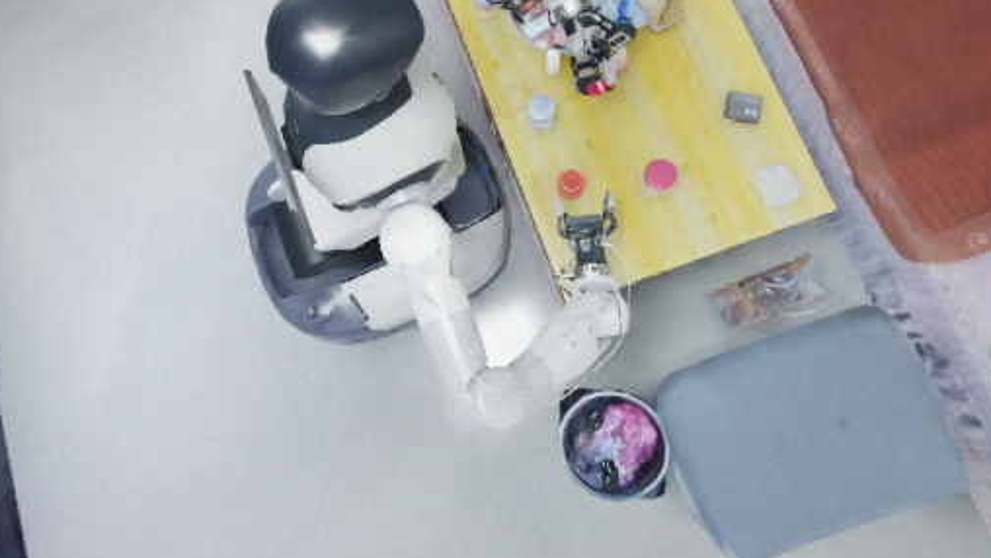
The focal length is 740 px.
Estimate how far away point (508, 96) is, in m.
1.72
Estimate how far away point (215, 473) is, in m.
2.28
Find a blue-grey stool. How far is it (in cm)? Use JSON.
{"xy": [736, 436], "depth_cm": 173.7}
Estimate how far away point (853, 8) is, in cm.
186.1
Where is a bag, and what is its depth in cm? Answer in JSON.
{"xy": [728, 301], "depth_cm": 201.2}
